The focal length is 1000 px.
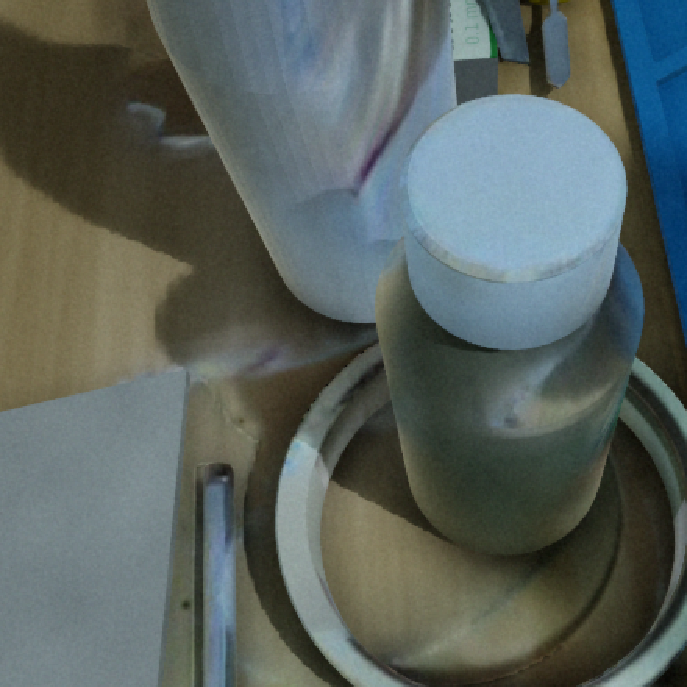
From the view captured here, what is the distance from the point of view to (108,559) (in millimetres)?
245

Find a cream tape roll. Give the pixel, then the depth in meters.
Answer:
[686,498], 0.218 meters

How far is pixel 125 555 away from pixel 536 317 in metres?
0.137

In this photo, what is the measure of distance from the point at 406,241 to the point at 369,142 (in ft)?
0.178

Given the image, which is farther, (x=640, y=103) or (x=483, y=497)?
(x=640, y=103)

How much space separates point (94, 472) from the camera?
25.6cm

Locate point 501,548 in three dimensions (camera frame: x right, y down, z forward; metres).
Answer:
(0.037, 0.048, 0.228)

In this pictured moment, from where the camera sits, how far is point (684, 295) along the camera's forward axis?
25.6 centimetres

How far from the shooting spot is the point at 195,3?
0.174 metres

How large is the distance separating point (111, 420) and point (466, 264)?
0.482 feet

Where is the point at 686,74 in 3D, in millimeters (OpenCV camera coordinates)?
(102, -80, 294)

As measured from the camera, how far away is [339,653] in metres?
0.212

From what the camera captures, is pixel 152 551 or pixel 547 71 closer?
pixel 152 551

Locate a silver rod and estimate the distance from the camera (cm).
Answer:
(224,633), 22.9 cm

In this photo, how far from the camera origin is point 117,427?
0.262m

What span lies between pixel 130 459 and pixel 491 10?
0.175 meters

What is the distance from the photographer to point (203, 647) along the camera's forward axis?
22.9 cm

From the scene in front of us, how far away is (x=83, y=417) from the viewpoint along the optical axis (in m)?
0.264

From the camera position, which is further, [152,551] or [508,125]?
[152,551]
